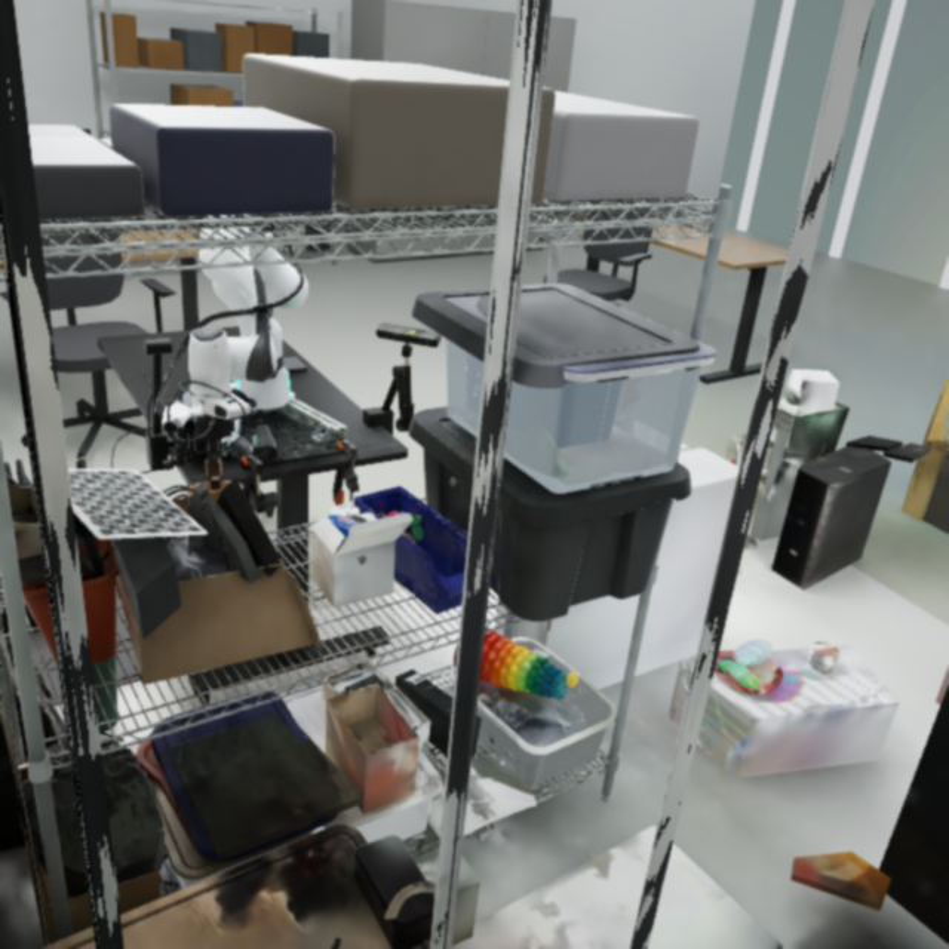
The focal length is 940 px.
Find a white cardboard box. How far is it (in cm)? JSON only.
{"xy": [331, 574], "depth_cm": 194.6}
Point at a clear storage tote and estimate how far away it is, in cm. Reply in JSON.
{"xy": [598, 429], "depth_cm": 181.5}
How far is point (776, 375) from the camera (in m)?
1.235
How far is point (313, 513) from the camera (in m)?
3.826
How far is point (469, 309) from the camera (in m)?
2.012
